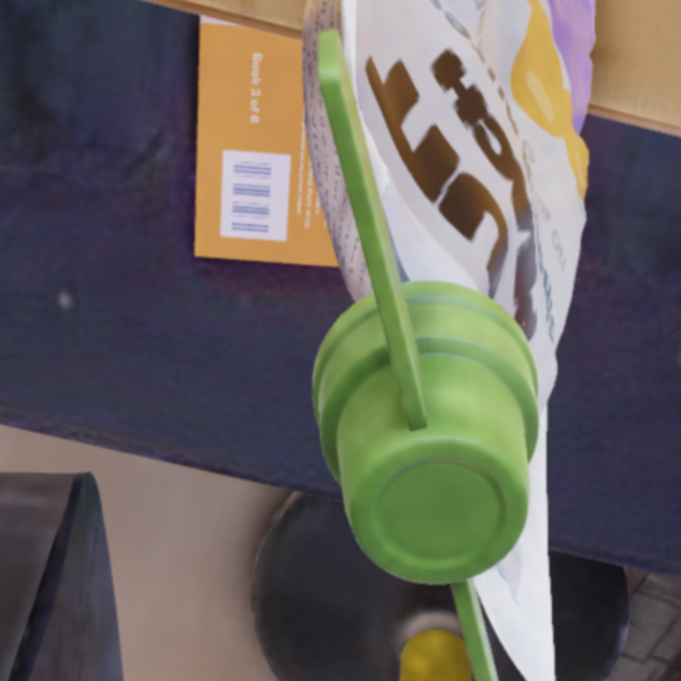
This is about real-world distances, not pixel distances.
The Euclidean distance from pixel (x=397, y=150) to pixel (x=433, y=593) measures 122 cm.
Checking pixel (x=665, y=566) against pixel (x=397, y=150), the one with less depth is pixel (x=397, y=150).
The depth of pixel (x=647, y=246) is 81 cm.
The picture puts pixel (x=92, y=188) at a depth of 81 cm.
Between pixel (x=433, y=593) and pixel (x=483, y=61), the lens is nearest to pixel (x=483, y=61).
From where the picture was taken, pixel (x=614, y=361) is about 84 cm away.
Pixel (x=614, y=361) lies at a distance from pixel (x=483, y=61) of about 70 cm.
